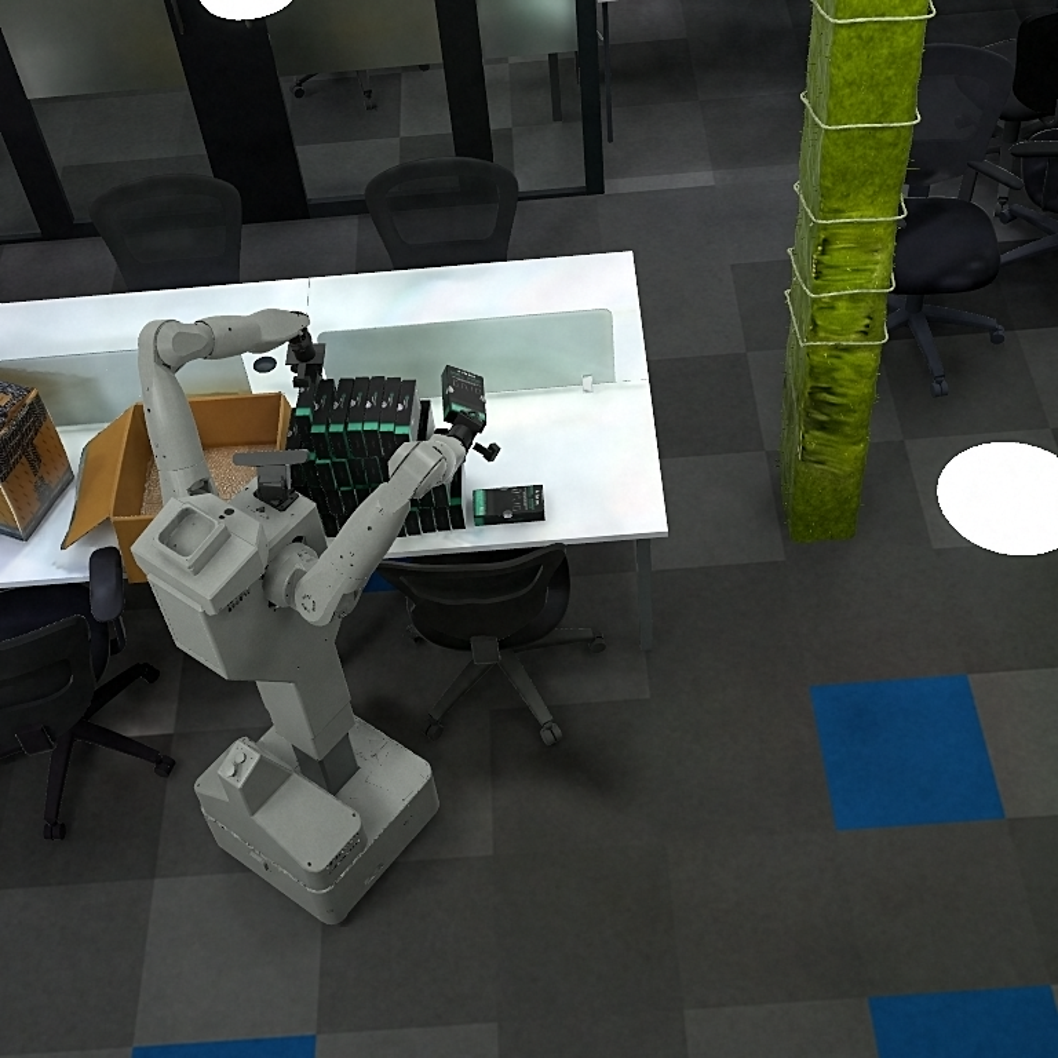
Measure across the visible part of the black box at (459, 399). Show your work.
Real size ~ 11.9 cm
Edge pixels: (442, 399), (486, 399)
Size in the image = 486 - 442 = 44 px
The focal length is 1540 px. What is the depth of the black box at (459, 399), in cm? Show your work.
Depth = focal length * real size / size in the image = 1540 * 11.9 / 44 = 416.5 cm
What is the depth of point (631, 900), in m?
4.364
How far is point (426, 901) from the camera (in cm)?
440.8
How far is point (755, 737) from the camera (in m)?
4.676
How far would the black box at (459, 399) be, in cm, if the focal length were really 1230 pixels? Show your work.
Depth = focal length * real size / size in the image = 1230 * 11.9 / 44 = 332.7 cm
